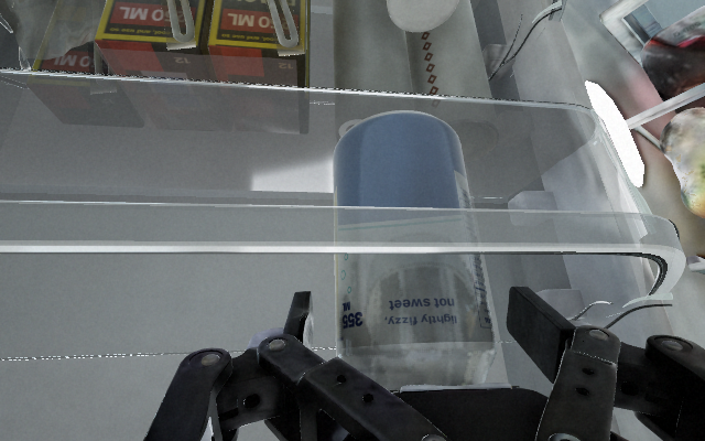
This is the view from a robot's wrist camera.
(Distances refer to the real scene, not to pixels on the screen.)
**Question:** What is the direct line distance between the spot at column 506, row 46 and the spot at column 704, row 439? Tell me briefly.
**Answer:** Close to 258 millimetres.

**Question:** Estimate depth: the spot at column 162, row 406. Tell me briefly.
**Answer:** Depth: 84 millimetres.

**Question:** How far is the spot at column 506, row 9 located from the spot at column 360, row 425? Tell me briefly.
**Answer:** approx 313 millimetres

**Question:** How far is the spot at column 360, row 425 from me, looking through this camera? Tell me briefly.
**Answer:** Approximately 74 millimetres.

